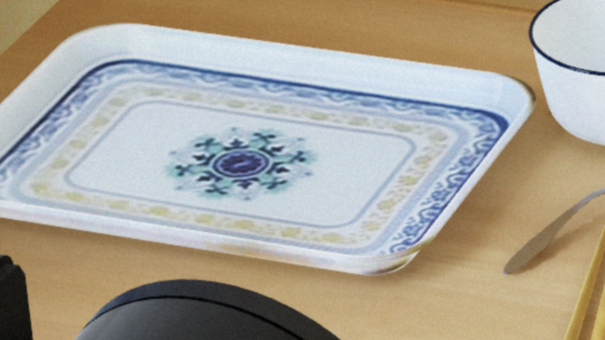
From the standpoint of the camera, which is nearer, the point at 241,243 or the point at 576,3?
the point at 241,243

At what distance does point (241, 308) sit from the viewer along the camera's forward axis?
1.178 meters

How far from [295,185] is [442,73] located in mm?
130

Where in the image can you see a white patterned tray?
(188,128)

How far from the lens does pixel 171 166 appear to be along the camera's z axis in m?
2.414

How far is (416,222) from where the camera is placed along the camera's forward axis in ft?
7.664

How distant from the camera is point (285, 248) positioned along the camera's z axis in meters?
2.285

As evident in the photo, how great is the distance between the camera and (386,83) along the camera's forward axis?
2470 mm

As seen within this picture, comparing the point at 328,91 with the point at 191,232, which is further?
the point at 328,91

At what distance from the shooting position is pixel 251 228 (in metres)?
2.344

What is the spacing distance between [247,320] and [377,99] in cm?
129.7

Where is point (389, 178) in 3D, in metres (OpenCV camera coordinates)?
(0.050, 0.005, 2.383)

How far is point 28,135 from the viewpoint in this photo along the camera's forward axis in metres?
2.459

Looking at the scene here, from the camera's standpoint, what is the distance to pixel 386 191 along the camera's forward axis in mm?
2369

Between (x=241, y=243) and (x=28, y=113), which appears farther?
(x=28, y=113)

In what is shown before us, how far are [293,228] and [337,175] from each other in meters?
0.064

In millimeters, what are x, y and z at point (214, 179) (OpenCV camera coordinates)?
(-51, 5, 2396)

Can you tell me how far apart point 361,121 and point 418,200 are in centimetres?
10.3
